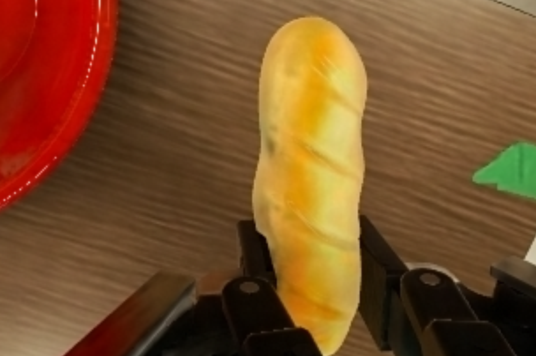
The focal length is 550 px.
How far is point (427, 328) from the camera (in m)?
0.10
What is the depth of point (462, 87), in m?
0.24
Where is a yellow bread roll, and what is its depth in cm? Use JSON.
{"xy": [290, 200], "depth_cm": 14.5}
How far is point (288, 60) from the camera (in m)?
0.14
